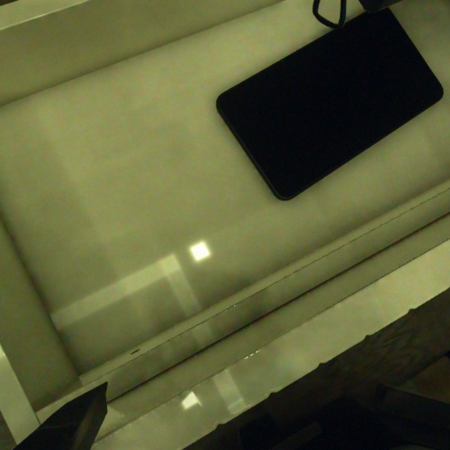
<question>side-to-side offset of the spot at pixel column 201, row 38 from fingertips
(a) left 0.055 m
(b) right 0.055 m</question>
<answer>(a) left 0.055 m</answer>
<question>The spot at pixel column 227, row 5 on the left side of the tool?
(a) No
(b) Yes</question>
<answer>(b) Yes</answer>
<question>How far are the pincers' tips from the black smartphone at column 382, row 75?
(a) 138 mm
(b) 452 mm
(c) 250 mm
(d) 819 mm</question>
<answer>(c) 250 mm</answer>
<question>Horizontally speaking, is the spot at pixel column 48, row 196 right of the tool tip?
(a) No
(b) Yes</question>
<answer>(a) No</answer>
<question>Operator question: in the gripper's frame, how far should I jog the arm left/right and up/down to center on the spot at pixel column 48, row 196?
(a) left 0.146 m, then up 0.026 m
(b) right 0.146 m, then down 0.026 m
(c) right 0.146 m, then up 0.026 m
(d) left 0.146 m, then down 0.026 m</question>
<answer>(a) left 0.146 m, then up 0.026 m</answer>
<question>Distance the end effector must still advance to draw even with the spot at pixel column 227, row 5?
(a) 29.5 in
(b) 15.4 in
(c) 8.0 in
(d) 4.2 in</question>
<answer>(c) 8.0 in</answer>
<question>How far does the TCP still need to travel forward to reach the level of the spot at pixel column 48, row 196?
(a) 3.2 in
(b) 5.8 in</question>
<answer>(b) 5.8 in</answer>
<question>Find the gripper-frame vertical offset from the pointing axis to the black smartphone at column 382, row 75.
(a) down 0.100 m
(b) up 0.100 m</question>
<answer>(b) up 0.100 m</answer>
